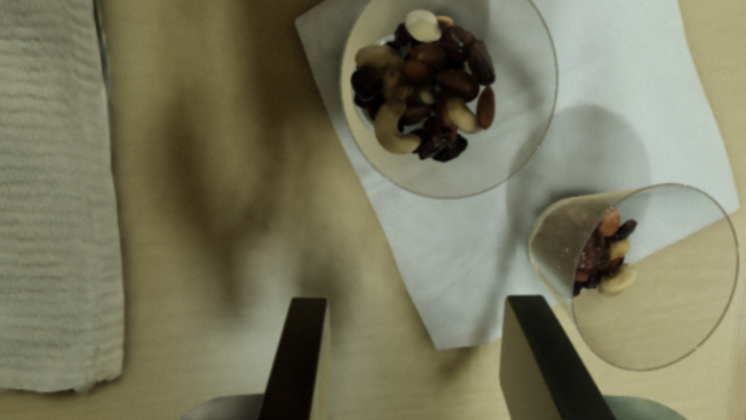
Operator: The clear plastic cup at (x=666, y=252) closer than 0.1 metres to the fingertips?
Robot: nope
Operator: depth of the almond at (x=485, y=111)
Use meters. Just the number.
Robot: 0.230
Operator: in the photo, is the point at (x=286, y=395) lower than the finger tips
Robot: yep
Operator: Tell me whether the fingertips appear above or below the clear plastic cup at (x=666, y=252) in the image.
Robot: below
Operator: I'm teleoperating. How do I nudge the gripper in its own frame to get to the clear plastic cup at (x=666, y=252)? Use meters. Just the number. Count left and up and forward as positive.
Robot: [-0.147, -0.055, 0.163]
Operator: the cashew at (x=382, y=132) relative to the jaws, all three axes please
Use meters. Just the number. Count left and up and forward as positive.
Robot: [0.005, 0.015, 0.135]
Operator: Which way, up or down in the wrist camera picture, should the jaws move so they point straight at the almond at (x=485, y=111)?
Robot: up
